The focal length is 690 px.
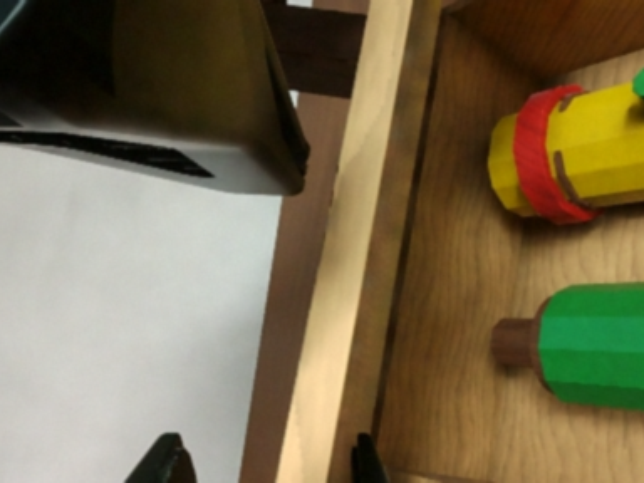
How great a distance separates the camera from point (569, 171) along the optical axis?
244 millimetres

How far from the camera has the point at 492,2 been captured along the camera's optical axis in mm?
274

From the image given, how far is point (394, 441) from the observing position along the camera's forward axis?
0.25 metres

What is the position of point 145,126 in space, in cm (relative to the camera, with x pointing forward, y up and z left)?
(3.6, 0.6, 0.9)

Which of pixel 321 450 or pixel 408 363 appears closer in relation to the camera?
pixel 321 450

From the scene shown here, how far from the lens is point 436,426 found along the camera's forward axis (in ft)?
0.87

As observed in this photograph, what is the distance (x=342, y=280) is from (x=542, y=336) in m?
0.18

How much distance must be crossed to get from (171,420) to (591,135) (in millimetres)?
294

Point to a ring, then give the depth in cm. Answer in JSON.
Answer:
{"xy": [529, 166], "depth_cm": 25.1}

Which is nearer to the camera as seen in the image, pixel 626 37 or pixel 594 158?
pixel 594 158

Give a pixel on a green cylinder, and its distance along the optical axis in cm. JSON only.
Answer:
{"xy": [643, 324], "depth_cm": 20.4}

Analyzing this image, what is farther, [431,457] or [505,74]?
[505,74]

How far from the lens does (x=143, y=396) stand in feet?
1.33

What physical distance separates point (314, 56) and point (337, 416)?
0.174ft

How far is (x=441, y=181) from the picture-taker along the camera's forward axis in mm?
277

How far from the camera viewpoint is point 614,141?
22.9 centimetres

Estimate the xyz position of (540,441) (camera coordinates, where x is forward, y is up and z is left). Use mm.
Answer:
(268, -79, -86)

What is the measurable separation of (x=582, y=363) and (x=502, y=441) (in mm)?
77

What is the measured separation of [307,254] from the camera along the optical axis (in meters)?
0.45
